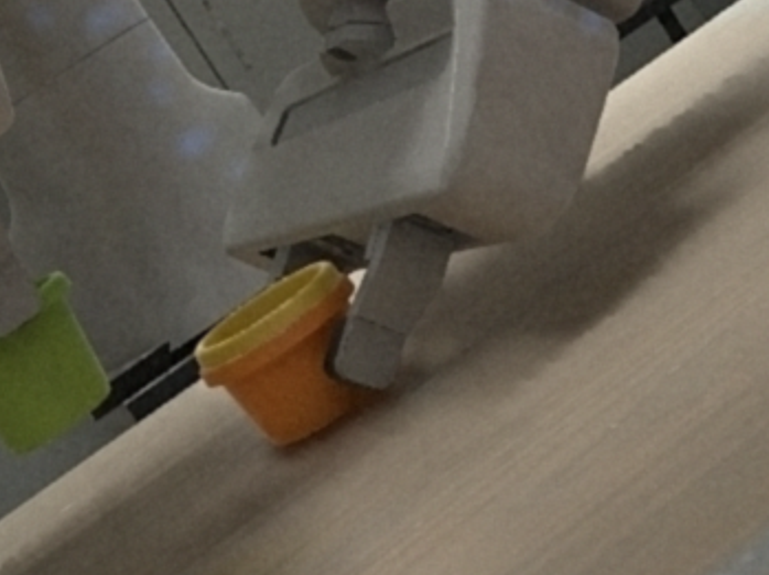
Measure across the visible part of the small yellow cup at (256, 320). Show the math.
True size ≈ 5.1 cm
Edges: (196, 361), (334, 268)
Size in pixels = sqrt((334 - 196)^2 + (361 - 268)^2) = 166 px
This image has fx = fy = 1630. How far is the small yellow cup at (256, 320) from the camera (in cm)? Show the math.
Distance = focal length * true size / size in pixels = 1630 * 5.1 / 166 = 50.1 cm
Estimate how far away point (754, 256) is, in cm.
40.1
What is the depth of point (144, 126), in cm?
78.9
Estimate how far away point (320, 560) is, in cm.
39.0
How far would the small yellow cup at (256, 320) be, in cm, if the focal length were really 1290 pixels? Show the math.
Distance = focal length * true size / size in pixels = 1290 * 5.1 / 166 = 39.6 cm
